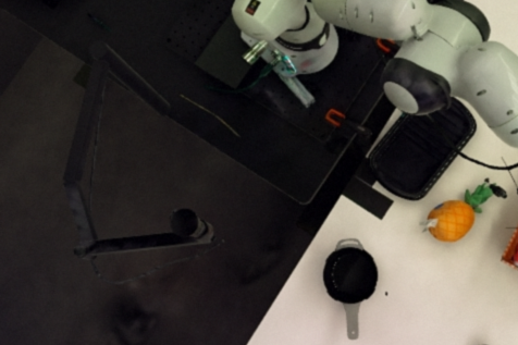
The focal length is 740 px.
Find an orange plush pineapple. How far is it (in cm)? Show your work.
Position in the image: (454, 228)
Endpoints: (450, 200), (468, 230)
Size in pixels = sqrt((468 - 450)^2 + (230 - 200)^2) = 35 px
True size: about 7.3 cm
Distance = focal length * true size / size in pixels = 740 * 7.3 / 35 = 154.3 cm
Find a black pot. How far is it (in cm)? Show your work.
Position in the image: (349, 269)
Endpoints: (323, 278), (370, 295)
Size in pixels = sqrt((370 - 323)^2 + (295 - 278)^2) = 50 px
True size: about 10.4 cm
Distance = focal length * true size / size in pixels = 740 * 10.4 / 50 = 153.9 cm
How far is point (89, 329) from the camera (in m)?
2.375
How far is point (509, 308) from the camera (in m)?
1.561
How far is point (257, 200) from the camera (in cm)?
244.6
